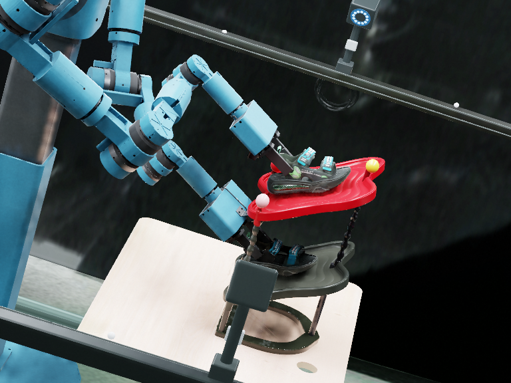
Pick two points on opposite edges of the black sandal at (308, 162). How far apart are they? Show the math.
Physical size ≈ 10.3 cm
Edges: (308, 192), (309, 147)
Apparent size = √((309 - 308)² + (192 - 147)²) = 45 px
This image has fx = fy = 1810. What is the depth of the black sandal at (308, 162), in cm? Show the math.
Distance from the camera = focal length × physical size / apparent size = 1810 × 10.3 / 45 = 414.3 cm
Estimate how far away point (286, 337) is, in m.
4.227
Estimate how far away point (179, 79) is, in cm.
396.8
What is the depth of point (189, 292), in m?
4.290
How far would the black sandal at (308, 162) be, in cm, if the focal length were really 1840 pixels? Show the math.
Distance from the camera = focal length × physical size / apparent size = 1840 × 10.3 / 45 = 421.2 cm
